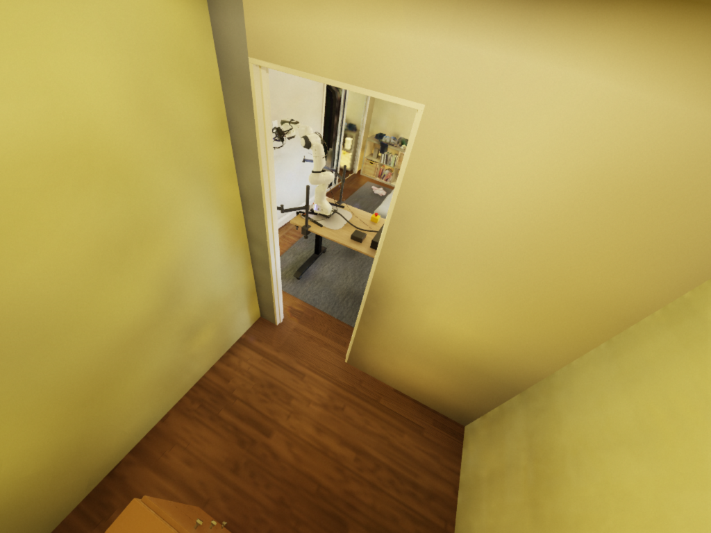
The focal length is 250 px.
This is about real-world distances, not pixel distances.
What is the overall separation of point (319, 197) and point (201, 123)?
4.297ft

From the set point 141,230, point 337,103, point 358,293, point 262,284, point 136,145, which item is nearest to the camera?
point 136,145

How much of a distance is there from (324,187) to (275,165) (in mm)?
1005

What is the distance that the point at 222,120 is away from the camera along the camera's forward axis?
1.267 meters

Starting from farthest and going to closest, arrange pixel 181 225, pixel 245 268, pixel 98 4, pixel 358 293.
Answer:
pixel 358 293
pixel 245 268
pixel 181 225
pixel 98 4

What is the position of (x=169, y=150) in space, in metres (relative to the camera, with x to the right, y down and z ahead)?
(-0.831, -0.520, 1.096)

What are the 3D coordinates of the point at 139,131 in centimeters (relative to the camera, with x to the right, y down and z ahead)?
(-85.4, -53.4, 96.8)

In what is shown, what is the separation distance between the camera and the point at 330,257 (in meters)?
3.291

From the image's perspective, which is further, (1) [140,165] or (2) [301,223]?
(2) [301,223]

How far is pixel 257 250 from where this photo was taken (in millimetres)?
1851

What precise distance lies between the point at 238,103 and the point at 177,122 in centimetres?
29.7

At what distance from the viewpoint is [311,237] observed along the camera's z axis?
353.9 centimetres

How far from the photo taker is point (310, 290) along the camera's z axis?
2.830 m

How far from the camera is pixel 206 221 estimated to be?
1429 millimetres

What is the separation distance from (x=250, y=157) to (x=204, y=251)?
635 millimetres

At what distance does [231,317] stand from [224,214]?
933 mm

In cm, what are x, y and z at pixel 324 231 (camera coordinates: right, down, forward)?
(-29.9, -33.9, 237.3)

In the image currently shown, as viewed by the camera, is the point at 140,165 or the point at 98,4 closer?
the point at 98,4

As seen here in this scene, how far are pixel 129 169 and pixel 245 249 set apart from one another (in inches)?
35.50

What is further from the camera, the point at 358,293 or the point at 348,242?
the point at 358,293

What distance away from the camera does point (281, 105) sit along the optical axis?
2681 mm

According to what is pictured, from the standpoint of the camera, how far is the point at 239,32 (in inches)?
39.97

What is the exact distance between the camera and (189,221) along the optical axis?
4.349 feet
